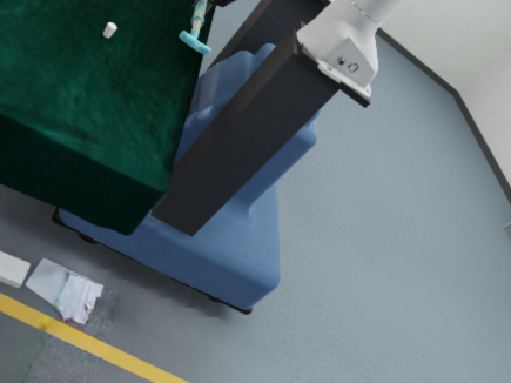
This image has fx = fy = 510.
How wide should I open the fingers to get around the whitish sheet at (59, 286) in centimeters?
11 centimeters
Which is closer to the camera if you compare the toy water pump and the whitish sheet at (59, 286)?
the toy water pump
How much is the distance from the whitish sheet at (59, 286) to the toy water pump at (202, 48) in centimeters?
77 centimeters
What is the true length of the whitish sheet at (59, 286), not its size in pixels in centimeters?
19 centimeters
